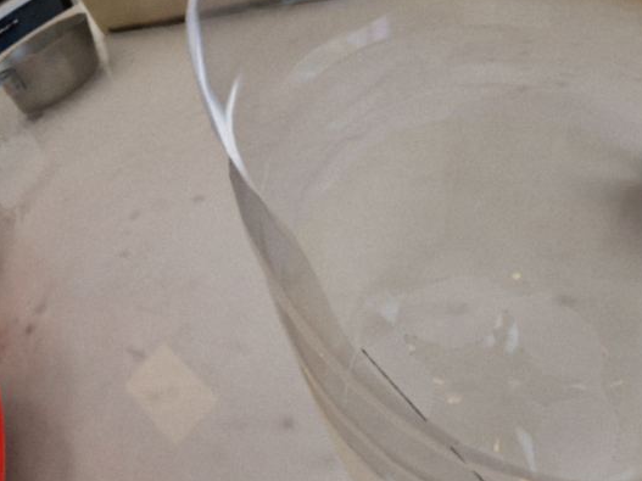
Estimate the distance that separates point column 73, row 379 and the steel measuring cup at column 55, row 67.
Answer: 17.5cm
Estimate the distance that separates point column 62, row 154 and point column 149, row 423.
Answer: 13.5cm
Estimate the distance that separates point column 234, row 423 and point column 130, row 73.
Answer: 19.5cm
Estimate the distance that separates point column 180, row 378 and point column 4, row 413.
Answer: 5.7cm
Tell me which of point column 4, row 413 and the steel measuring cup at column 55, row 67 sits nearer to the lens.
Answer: Point column 4, row 413
